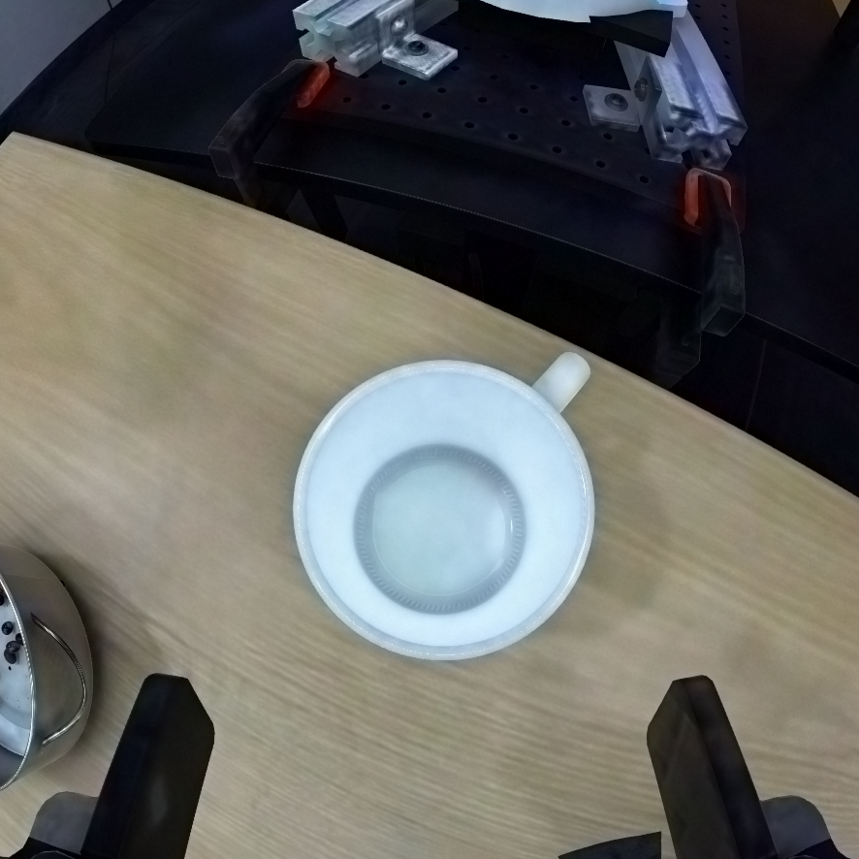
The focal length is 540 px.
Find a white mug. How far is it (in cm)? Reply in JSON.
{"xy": [451, 554], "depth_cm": 21.2}
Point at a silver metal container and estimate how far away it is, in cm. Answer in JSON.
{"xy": [45, 614], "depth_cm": 17.2}
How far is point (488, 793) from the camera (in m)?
0.186
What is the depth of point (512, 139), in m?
0.269
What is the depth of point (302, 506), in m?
0.133
